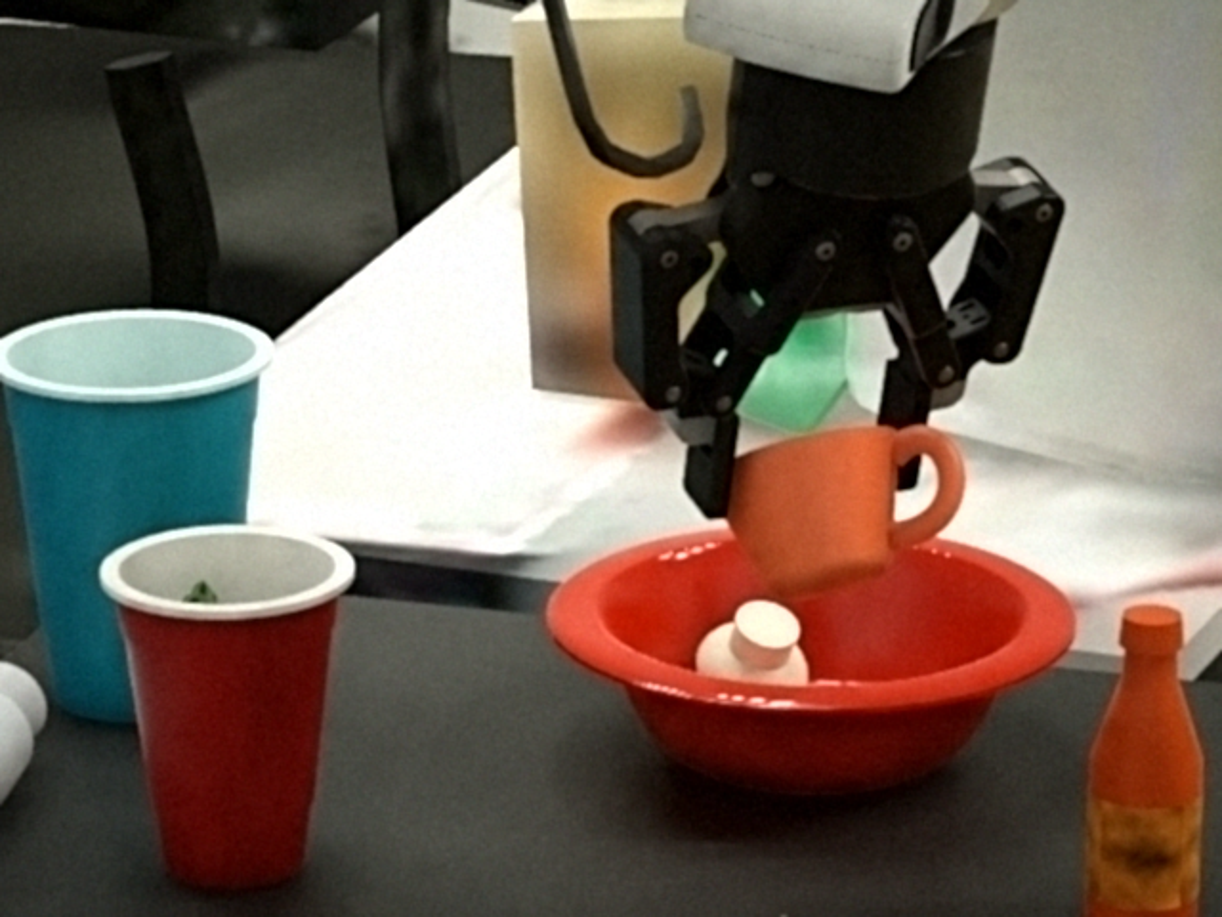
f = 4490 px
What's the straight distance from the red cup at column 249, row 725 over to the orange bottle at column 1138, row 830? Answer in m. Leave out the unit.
0.27
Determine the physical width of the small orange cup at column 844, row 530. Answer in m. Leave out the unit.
0.07
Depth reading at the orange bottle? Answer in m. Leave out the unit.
1.35
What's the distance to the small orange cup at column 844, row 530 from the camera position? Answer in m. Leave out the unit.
1.36
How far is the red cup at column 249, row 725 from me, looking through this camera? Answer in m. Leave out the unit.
1.38
